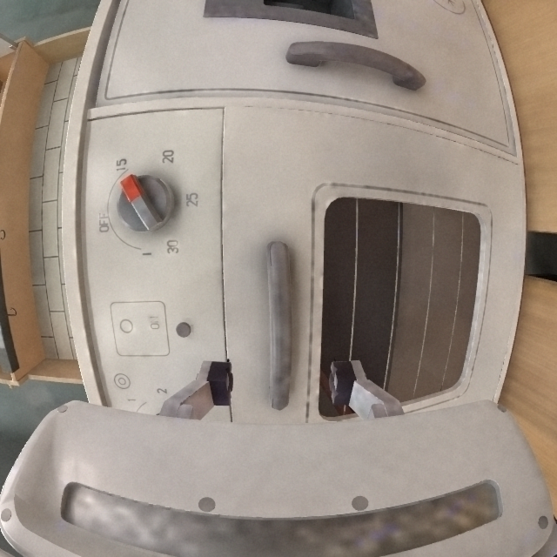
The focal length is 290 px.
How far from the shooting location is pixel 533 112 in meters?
0.213

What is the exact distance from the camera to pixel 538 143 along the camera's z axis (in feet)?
0.719

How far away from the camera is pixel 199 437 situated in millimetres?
88

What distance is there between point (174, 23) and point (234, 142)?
0.131 meters

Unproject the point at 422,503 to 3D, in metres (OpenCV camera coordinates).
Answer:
(0.045, 0.070, 0.063)

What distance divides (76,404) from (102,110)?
0.649 ft

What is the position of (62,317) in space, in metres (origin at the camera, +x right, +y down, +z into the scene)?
(-0.397, 0.071, 0.424)

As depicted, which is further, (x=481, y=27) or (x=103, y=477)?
(x=481, y=27)

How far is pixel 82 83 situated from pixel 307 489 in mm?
278

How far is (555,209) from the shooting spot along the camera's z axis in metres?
0.214

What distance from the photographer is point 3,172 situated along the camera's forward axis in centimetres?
29.3

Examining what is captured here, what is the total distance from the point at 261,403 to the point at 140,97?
260 mm

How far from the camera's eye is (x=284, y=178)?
196mm

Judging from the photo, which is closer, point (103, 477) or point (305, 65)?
point (103, 477)

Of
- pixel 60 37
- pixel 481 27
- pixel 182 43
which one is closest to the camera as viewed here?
pixel 182 43

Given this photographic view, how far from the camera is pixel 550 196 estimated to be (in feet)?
0.718

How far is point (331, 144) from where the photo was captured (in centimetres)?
19.7
